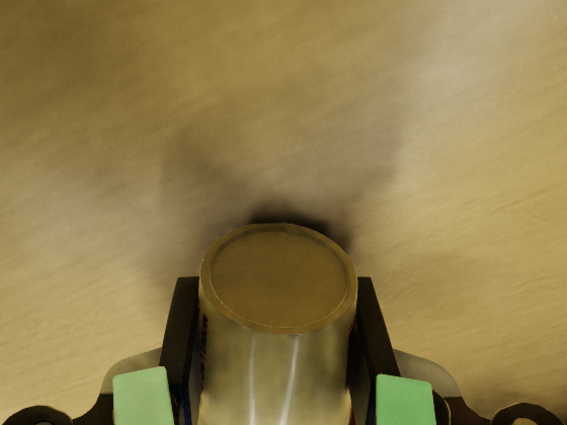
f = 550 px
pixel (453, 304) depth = 0.173 m
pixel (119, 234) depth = 0.145 m
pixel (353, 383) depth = 0.132 m
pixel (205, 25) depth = 0.104 m
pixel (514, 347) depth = 0.192 m
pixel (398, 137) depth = 0.125 m
